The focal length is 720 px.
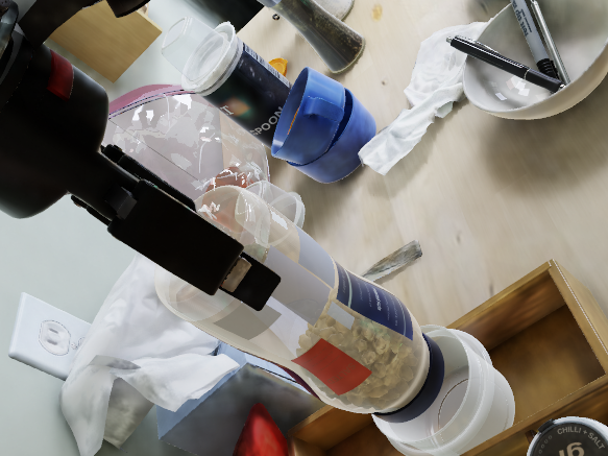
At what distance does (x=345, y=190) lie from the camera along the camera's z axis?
31.87 inches

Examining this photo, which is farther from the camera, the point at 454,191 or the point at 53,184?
the point at 454,191

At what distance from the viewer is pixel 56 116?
0.988ft

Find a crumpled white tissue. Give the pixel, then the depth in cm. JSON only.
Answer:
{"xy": [108, 383], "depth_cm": 55.5}

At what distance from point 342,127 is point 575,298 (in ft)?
1.432

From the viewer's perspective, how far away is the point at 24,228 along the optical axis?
67.6 centimetres

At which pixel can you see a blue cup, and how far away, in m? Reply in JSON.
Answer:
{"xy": [319, 121], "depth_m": 0.762}

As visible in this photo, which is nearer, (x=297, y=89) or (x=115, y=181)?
(x=115, y=181)

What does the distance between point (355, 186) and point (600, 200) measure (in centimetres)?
28.7

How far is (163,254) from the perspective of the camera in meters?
0.306

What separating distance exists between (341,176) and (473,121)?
163 millimetres

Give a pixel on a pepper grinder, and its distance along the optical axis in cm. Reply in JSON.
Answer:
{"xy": [300, 13], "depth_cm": 87.9}

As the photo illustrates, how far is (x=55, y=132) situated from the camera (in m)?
0.301

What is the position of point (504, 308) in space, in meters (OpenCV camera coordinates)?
(0.145, 0.058, 0.533)

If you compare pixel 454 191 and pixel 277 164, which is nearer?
pixel 454 191

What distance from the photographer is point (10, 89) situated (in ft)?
0.940

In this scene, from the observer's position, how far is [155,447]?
2.105 feet

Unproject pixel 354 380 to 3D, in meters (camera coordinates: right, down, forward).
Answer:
(0.030, 0.091, 0.436)

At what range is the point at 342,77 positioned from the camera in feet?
3.058

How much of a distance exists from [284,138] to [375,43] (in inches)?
7.24
